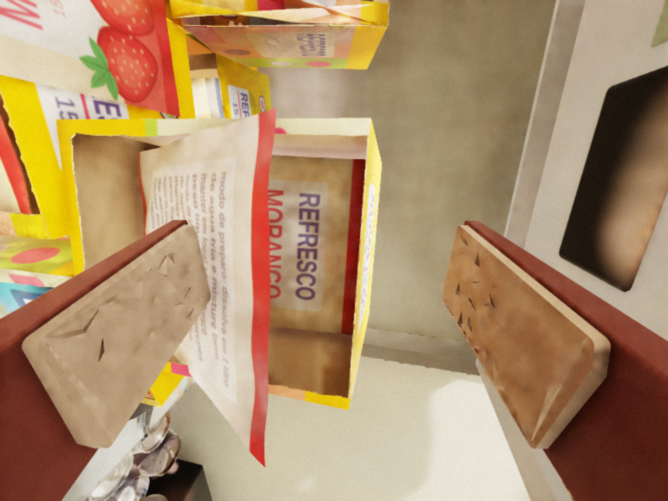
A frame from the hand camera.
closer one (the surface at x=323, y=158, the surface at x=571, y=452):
The surface at x=571, y=452
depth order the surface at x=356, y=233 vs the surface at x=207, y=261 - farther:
The surface at x=356, y=233
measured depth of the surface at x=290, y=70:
0.342 m
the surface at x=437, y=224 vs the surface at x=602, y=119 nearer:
The surface at x=602, y=119
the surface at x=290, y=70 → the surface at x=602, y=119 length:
0.325 m
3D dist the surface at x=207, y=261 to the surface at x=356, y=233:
0.068 m
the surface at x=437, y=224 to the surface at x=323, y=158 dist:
0.276 m
